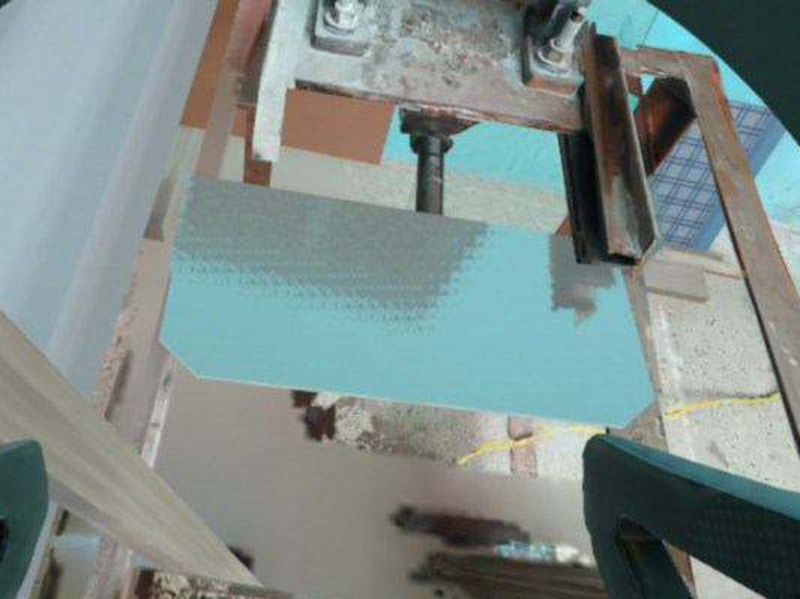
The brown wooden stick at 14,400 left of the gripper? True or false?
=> true
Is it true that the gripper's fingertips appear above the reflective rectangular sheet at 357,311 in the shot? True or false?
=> false
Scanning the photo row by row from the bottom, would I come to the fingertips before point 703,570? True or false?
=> false
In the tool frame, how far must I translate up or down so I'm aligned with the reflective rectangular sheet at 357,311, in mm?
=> down 103 mm
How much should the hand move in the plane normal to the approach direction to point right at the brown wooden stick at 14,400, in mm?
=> left 99 mm / down 36 mm
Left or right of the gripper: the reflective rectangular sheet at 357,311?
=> right
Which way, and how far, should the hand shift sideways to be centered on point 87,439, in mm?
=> left 95 mm
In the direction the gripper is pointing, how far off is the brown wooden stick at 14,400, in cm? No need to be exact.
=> 9 cm
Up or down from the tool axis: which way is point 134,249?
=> down
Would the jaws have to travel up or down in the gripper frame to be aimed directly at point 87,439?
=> down
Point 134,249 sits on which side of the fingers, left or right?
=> left
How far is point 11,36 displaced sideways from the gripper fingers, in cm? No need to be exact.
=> left 18 cm
